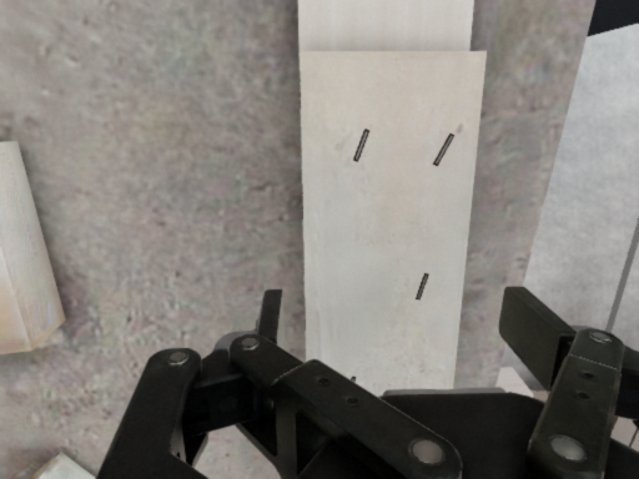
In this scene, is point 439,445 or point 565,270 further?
point 565,270

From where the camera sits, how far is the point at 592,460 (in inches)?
2.73

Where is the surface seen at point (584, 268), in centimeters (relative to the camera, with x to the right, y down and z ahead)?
(83.9, 9.3, 128.0)

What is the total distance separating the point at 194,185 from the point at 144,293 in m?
0.07

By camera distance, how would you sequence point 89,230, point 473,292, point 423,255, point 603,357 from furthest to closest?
point 473,292, point 89,230, point 423,255, point 603,357

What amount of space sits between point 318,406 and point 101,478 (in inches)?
1.61

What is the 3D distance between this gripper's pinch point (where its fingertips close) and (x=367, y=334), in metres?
0.03

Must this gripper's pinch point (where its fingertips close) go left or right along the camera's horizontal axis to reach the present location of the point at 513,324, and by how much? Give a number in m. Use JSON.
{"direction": "right", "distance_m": 0.044}

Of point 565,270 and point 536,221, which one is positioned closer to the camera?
point 536,221

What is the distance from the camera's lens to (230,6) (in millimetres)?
188

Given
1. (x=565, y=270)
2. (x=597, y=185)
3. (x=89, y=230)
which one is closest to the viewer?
(x=89, y=230)

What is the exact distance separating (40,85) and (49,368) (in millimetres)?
156

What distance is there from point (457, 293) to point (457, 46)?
0.11m

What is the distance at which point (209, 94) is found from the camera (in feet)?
0.65

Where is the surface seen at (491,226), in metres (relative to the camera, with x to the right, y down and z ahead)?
(0.095, -0.007, 0.224)

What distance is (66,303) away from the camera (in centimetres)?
22.4

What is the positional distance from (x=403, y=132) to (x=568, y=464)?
132mm

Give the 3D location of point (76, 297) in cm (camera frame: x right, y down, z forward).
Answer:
(-13.4, 3.2, 22.3)

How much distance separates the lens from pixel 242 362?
0.346ft

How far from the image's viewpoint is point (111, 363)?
23.6 centimetres

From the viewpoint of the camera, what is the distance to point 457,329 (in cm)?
20.0

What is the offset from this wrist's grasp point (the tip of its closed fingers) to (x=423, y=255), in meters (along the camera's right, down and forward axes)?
(0.019, -0.016, 0.014)

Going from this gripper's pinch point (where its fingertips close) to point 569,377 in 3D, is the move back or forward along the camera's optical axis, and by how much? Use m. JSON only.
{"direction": "back", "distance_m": 0.082}

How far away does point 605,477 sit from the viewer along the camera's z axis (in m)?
0.07

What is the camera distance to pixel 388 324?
0.20 meters

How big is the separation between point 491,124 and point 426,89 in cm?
6.2
